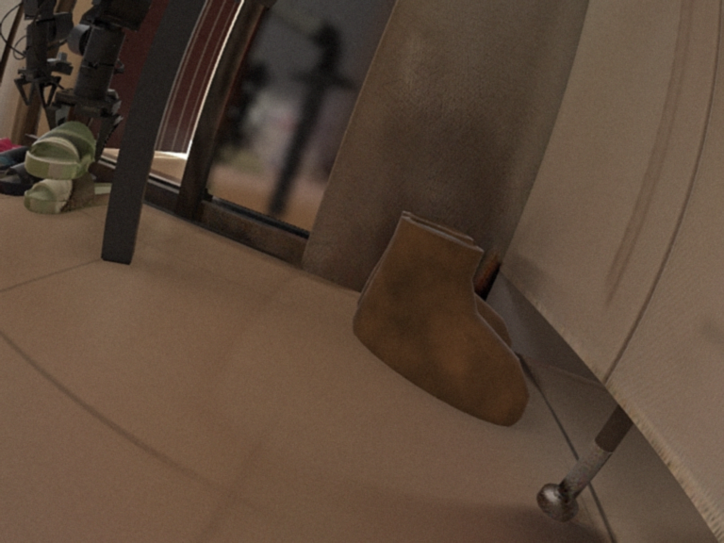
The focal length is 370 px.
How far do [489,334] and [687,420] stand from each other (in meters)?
0.257

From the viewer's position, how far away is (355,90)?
1.952ft

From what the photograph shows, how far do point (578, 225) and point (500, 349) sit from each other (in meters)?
0.159

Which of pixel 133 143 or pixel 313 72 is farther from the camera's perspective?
pixel 313 72

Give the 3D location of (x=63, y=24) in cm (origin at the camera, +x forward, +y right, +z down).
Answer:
(52.6, -69.5, -57.6)

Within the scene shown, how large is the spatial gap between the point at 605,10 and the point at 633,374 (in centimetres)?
52.9

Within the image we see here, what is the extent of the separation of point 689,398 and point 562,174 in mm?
370

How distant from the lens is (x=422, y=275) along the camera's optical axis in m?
0.395

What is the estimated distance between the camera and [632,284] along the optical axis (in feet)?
0.755

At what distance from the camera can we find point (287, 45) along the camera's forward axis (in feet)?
1.940

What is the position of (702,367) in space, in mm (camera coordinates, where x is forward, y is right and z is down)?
(136, 184, 52)

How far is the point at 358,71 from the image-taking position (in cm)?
58.6

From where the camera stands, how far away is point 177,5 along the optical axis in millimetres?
311

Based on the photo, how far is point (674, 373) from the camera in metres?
0.157

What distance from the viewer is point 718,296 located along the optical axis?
0.455 feet

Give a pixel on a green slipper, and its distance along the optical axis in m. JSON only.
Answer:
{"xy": [71, 147], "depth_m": 0.360}

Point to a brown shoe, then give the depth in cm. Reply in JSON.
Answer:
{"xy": [403, 321], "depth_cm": 40.8}

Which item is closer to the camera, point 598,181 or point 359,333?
point 598,181

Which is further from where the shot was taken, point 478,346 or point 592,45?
point 592,45
